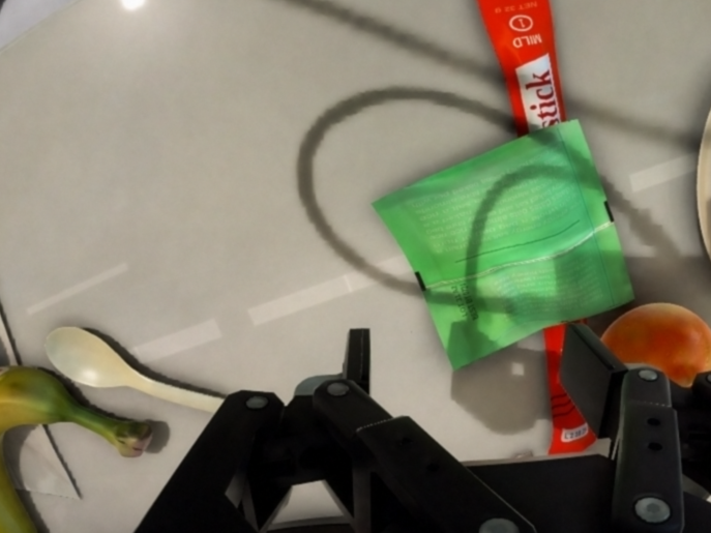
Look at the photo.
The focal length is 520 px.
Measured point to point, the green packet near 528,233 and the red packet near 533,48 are 3.3 in apart.
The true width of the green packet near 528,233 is 3.8 in.
